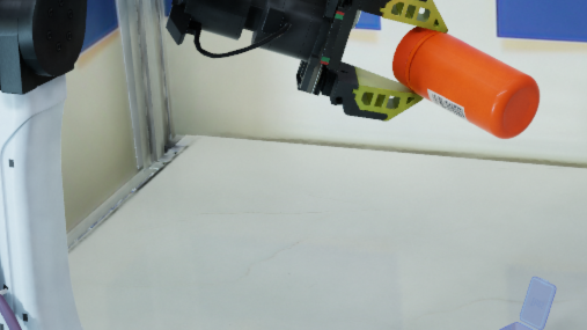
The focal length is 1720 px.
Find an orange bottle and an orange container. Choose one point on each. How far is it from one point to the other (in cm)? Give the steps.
Orange bottle: pixel (496, 111), depth ≈ 126.9 cm
Orange container: pixel (420, 34), depth ≈ 133.5 cm
Offset across the image ≈ 7.8 cm
Depth offset = 133.5 - 126.9 = 6.6 cm
Straight-line distance = sqrt(offset across the image^2 + depth offset^2) = sqrt(7.8^2 + 6.6^2) = 10.2 cm
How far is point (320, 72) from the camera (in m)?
1.330
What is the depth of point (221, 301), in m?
1.539
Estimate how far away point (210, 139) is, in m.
1.904
